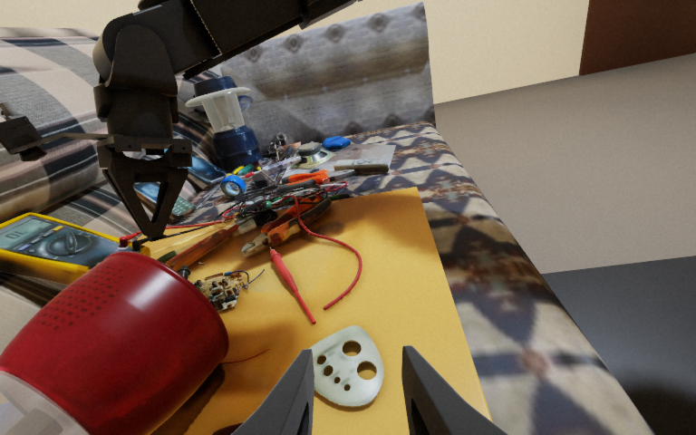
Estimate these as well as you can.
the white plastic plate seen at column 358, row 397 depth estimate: 21.7 centimeters
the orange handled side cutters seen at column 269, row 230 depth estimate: 43.9 centimeters
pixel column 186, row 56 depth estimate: 32.2 centimeters
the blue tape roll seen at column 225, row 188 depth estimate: 64.0 centimeters
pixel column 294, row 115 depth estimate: 87.2 centimeters
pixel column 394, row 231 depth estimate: 39.3 centimeters
